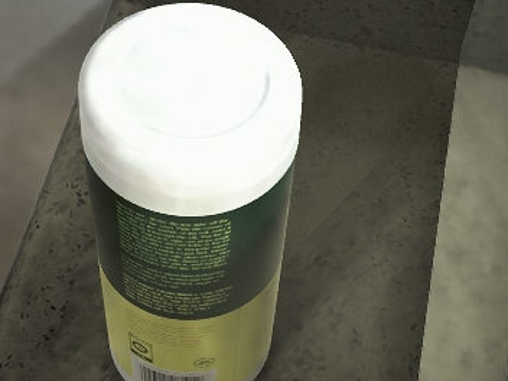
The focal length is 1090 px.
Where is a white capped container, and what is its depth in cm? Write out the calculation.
Location: (220, 267)
Opposite edges: (101, 278), (278, 282)
Size in pixels = sqrt((278 - 101)^2 + (282 - 278)^2) = 177 px
Actual size ≈ 7.9 cm
Depth = focal length * actual size / size in pixels = 1090 * 7.9 / 177 = 48.6 cm
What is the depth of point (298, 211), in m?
0.637
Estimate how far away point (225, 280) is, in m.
0.453
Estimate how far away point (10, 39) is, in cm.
78.7
